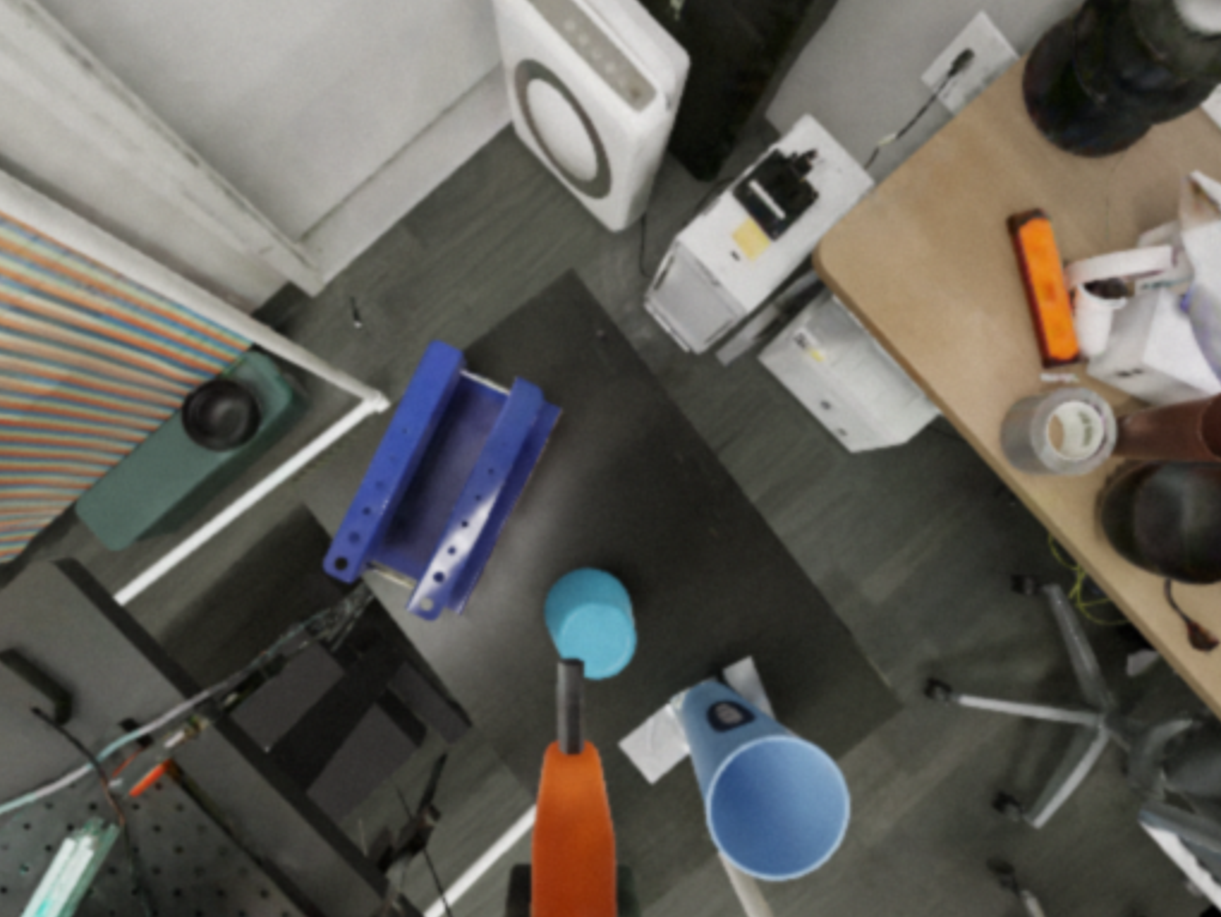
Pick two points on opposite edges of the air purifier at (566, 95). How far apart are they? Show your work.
Physical size ≈ 44.7 cm
Opposite edges: (521, 141), (648, 14)
Size in pixels = √((648 - 521)² + (141 - 14)²) = 180 px
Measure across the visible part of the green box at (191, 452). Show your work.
Physical size ≈ 22.9 cm
Opposite edges: (165, 422), (224, 490)
Size in pixels = √((224 - 165)² + (490 - 422)²) = 90 px
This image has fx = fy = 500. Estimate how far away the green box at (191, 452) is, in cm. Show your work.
Distance from the camera = focal length × physical size / size in pixels = 500 × 22.9 / 90 = 127.2 cm
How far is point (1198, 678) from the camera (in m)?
0.704
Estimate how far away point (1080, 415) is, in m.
0.672
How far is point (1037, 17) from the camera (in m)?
0.845
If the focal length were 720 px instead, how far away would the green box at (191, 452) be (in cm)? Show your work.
Distance from the camera = focal length × physical size / size in pixels = 720 × 22.9 / 90 = 183.2 cm
